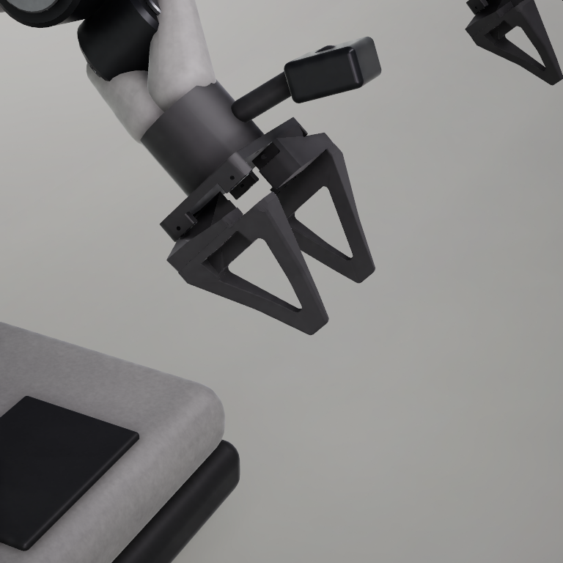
The distance between the lens and the point at <300, 155> is 0.8 m.
The distance between the lens and the point at <67, 434> is 1.4 m.
The distance between the lens and the point at <485, 43> is 1.2 m.
The distance between the lens and the point at <167, 160> is 0.8 m.
